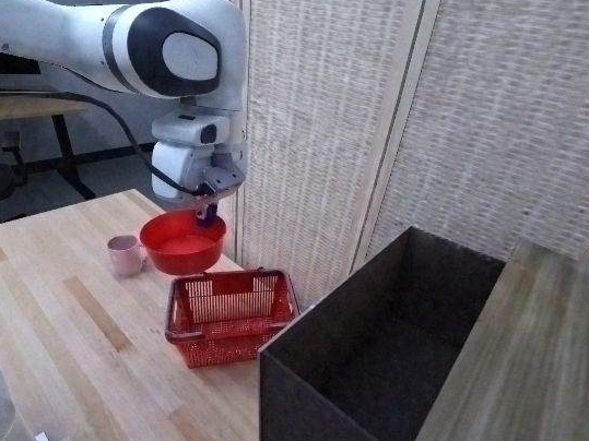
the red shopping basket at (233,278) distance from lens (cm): 84.0
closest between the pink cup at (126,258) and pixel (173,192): pixel (173,192)
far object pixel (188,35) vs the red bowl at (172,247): red bowl at (172,247)
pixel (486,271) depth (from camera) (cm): 47.0
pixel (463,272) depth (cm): 49.5
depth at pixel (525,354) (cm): 28.6
